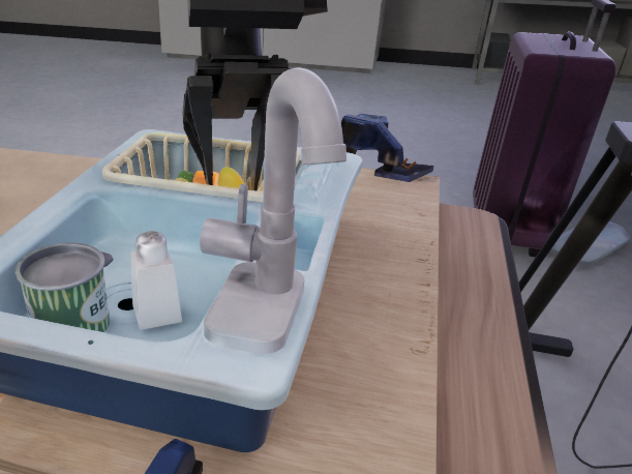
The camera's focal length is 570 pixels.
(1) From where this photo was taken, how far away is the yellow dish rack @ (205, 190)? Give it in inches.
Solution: 21.3 in
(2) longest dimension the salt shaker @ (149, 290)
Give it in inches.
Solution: 3.1 in
